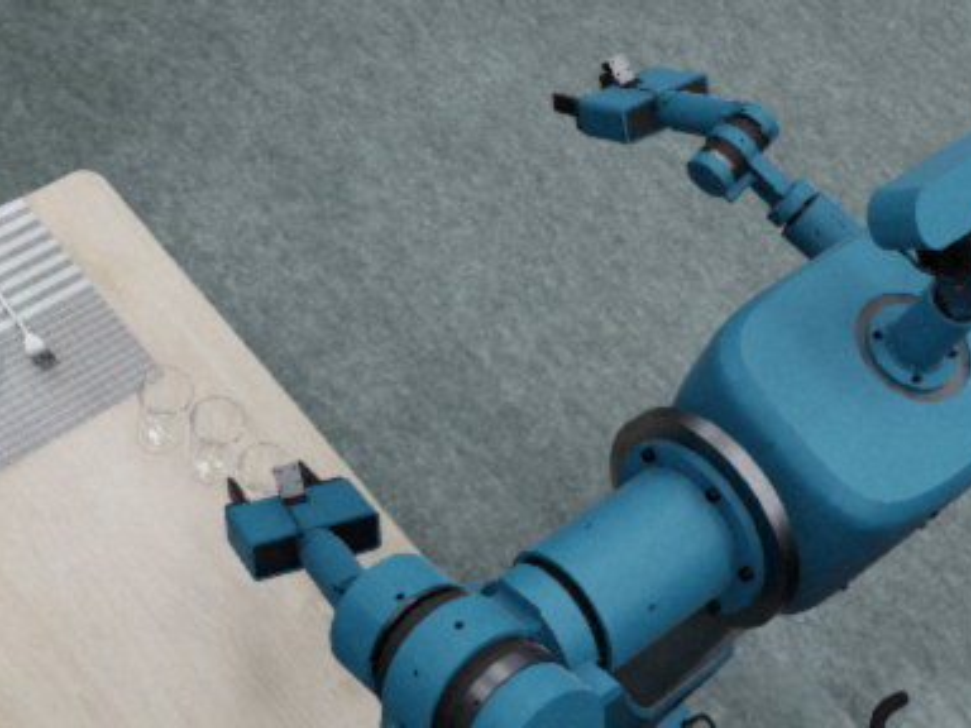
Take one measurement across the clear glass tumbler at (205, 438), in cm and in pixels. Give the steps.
Physical size ≈ 6.0 cm
Endpoints: (187, 435), (239, 445)
Size in the image = √((239 − 187)² + (445 − 435)²) = 53 px
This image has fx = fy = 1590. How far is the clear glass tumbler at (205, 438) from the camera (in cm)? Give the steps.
Distance from the camera = focal length × physical size / size in the image = 1590 × 6.0 / 53 = 180.0 cm
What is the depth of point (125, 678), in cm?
171.1
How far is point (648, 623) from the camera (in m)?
1.069
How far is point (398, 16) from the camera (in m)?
3.090
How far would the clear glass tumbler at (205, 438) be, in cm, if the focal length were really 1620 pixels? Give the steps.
Distance from the camera = focal length × physical size / size in the image = 1620 × 6.0 / 53 = 183.4 cm
